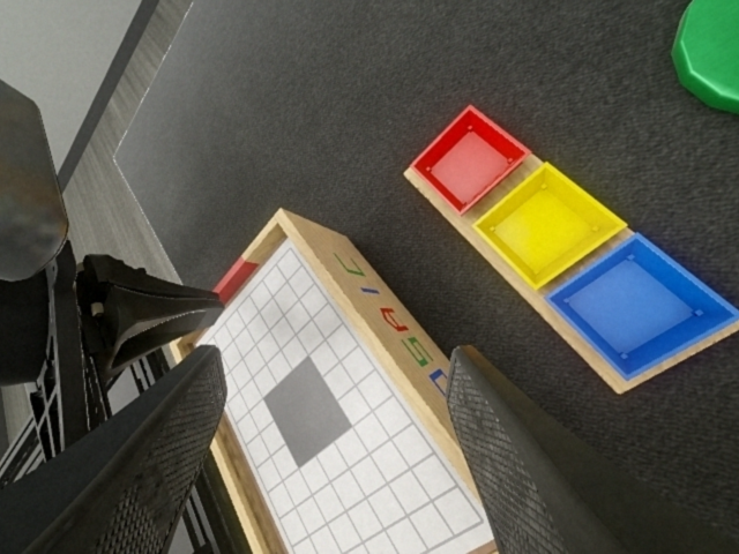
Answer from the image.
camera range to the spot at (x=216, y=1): 422 mm
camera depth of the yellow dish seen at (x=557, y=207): 217 mm
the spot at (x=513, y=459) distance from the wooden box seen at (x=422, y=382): 108 mm
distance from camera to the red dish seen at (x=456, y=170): 247 mm
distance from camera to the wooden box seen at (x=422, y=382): 171 mm
